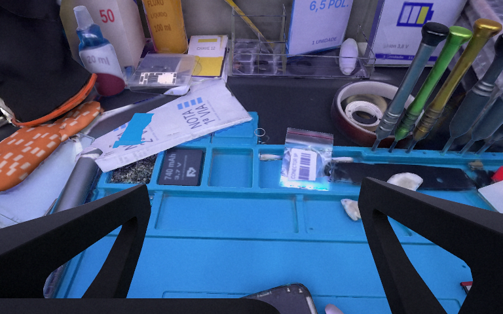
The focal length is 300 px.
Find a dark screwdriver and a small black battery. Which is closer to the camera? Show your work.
Dark screwdriver: pixel (471, 109), depth ≈ 21.8 cm
Small black battery: pixel (181, 161), depth ≈ 25.4 cm
Comparison: 21.8 < 25.4
Closer: dark screwdriver
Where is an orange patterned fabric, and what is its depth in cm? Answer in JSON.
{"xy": [19, 156], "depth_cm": 24.2}
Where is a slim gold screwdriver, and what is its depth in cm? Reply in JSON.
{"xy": [484, 28], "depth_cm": 17.7}
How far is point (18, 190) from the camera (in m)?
0.24
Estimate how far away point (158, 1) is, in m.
0.32
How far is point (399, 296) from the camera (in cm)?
9.4
